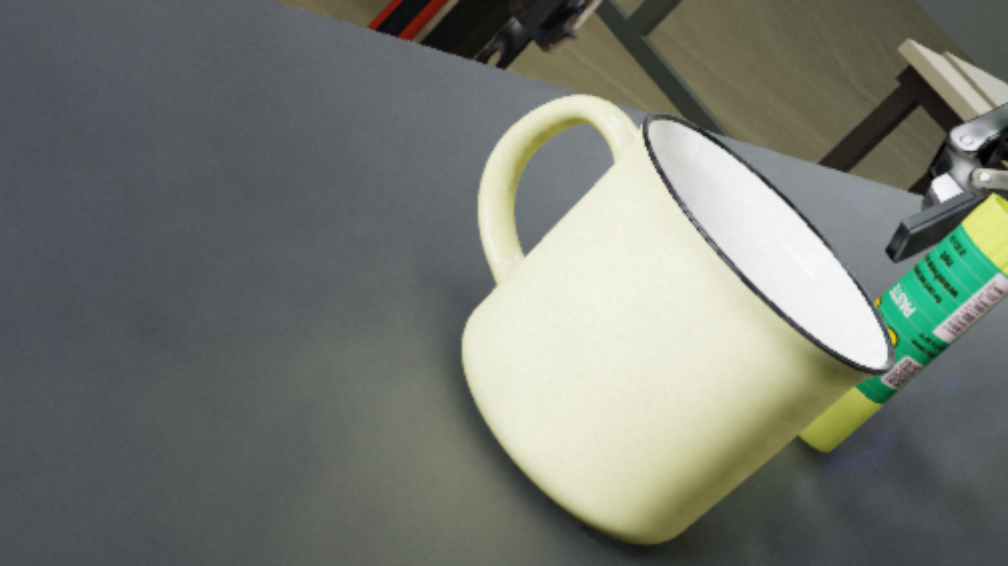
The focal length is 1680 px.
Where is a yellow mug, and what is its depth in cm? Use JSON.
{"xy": [707, 255], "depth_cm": 42.2}
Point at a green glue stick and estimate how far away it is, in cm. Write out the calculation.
Position in the image: (994, 261)
Edge pixels: (910, 269), (966, 330)
Apparent size = sqrt((966 - 910)^2 + (330 - 269)^2) = 83 px
Real size ≈ 2.9 cm
Distance from the camera = focal length * real size / apparent size = 1680 * 2.9 / 83 = 58.7 cm
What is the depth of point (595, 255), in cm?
44.5
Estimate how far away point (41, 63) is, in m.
0.436
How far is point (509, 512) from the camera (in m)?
0.434
